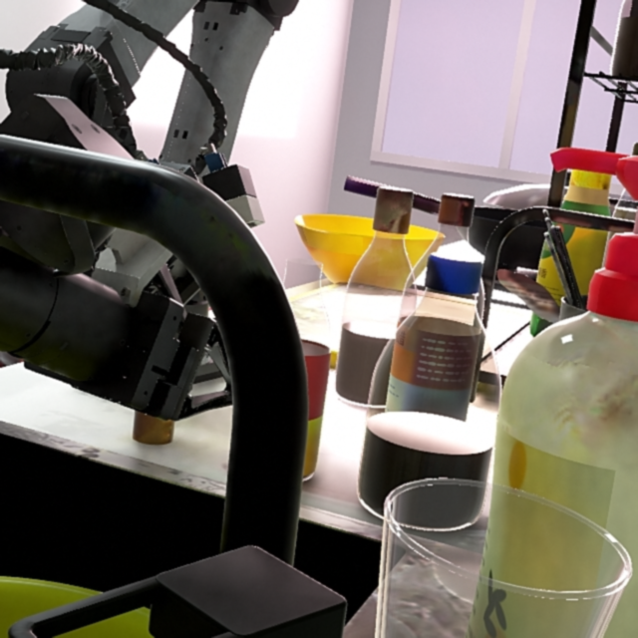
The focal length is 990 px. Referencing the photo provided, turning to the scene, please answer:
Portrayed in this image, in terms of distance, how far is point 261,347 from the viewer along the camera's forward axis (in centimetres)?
31.3

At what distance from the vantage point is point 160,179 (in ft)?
1.10

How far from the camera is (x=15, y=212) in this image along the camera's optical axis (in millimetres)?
473

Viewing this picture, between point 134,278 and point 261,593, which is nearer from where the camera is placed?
point 261,593

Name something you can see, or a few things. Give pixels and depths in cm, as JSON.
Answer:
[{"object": "black kitchen faucet spout", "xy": [174, 195], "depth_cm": 32.9}]

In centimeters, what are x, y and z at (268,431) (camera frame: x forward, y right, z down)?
(31.4, -1.6, 3.6)

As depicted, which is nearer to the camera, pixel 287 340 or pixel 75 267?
pixel 287 340

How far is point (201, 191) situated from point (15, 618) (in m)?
0.43

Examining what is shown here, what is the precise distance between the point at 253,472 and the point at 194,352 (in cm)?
25.1

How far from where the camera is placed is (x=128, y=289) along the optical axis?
55.9 cm

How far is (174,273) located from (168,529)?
0.20m

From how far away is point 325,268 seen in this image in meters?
1.50

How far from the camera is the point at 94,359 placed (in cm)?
54.6

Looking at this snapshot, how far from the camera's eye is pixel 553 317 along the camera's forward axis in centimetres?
93.5

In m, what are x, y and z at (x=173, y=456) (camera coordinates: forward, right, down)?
(0.736, -0.108, 0.102)

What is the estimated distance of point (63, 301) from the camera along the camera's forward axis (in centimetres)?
51.9

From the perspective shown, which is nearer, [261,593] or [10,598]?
[261,593]

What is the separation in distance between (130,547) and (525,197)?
148.9 centimetres
